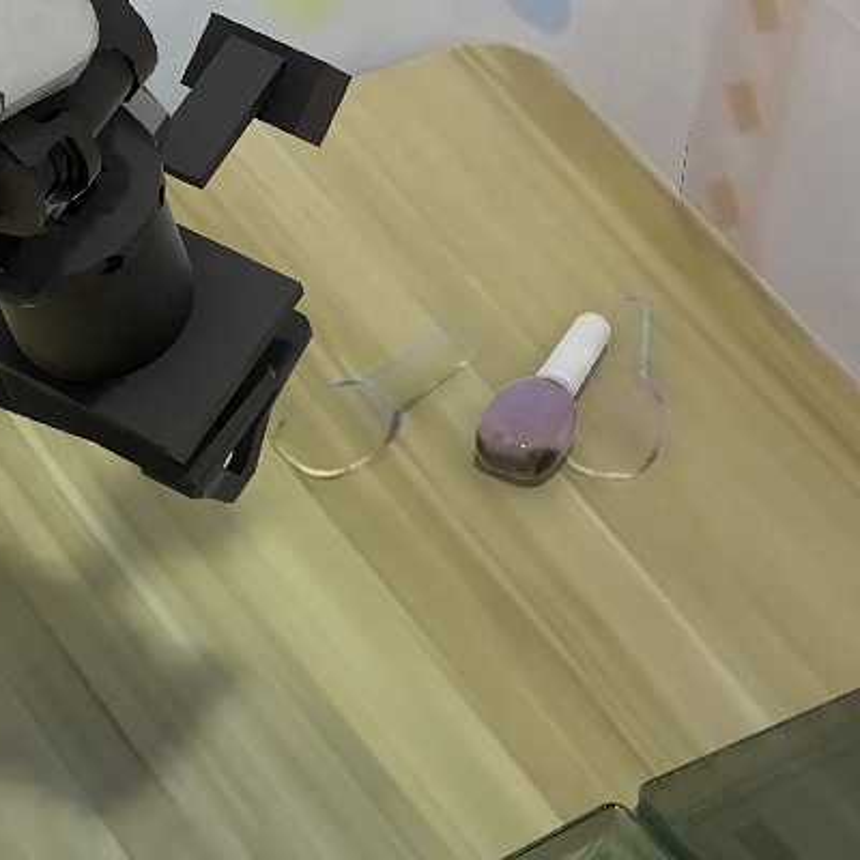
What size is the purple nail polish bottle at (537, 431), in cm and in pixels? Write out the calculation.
Physical size ≈ 3.3 cm
Opposite edges: (486, 406), (567, 447)
Size in pixels = √((567 - 486)² + (447 - 406)²) = 91 px
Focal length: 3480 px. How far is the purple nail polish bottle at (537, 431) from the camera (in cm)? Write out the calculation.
Depth = focal length × physical size / size in pixels = 3480 × 3.3 / 91 = 126.2 cm
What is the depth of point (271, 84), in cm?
104.8
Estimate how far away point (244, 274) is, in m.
1.033
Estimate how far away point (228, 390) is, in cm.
101.7
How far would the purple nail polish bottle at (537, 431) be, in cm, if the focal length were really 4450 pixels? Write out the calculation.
Depth = focal length × physical size / size in pixels = 4450 × 3.3 / 91 = 161.4 cm
